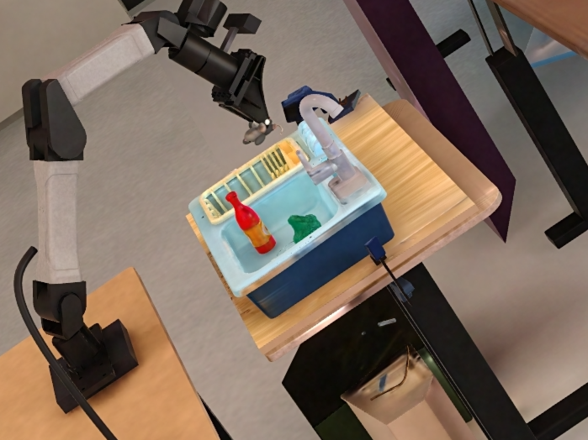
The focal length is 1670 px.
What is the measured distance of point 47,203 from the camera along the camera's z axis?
8.645 ft

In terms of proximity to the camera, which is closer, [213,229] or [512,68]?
[213,229]

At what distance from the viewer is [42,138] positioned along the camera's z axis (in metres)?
2.624

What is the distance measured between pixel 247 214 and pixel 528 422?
2.592ft

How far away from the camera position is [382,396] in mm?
3107

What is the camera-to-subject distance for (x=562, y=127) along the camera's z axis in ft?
11.423

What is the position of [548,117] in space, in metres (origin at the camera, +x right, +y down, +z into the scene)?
(0.530, -0.212, 3.467)

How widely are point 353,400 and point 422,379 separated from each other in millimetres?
150

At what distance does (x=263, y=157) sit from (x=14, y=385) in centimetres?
58.5

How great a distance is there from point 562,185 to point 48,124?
135.0cm

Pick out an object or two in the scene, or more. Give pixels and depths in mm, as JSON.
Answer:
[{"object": "red bottle", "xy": [263, 243], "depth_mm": 2589}, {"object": "grey faucet spout", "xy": [330, 149], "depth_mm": 2471}, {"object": "cardboard box", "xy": [400, 418], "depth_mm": 3026}, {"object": "blue clamp", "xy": [378, 257], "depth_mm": 2401}, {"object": "yellow dish rack", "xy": [291, 146], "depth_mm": 2732}]

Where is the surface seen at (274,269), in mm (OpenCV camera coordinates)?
(-28, 71, 2423)

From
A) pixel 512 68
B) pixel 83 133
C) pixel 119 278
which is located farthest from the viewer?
pixel 512 68

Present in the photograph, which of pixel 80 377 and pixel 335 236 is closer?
pixel 335 236

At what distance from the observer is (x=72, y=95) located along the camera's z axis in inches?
103.56

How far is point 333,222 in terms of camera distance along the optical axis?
95.66 inches

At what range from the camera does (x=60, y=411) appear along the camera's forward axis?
2687mm

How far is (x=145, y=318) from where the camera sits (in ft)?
9.147
